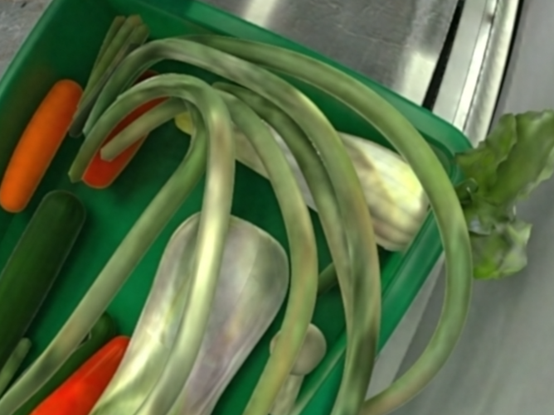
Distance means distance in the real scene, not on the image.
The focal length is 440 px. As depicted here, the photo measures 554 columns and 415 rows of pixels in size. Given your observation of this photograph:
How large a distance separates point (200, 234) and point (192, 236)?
0.047 metres

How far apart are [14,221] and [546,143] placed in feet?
1.001

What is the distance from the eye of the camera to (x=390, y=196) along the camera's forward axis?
0.172 metres

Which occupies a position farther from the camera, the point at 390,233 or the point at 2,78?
the point at 2,78

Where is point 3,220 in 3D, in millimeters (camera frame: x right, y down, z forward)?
(-187, 9, 258)

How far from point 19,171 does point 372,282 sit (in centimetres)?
21.3

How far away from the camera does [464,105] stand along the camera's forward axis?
0.892 ft

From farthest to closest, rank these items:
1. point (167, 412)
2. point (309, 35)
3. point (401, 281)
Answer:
1. point (309, 35)
2. point (401, 281)
3. point (167, 412)

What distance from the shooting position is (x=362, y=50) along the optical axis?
0.240 m

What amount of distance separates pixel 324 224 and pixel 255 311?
2.23 inches

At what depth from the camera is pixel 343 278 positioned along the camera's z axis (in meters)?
0.139

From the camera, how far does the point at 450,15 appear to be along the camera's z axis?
234mm

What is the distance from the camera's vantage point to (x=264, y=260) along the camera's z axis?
179 mm

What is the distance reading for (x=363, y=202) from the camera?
13.1cm

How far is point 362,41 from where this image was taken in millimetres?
241

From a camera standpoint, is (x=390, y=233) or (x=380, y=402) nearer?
(x=380, y=402)

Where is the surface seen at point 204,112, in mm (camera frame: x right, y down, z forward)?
(-25, -33, 145)

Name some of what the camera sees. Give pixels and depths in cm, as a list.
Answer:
- orange vegetable (51, 132): 23.0 cm
- cucumber (42, 248): 22.3 cm
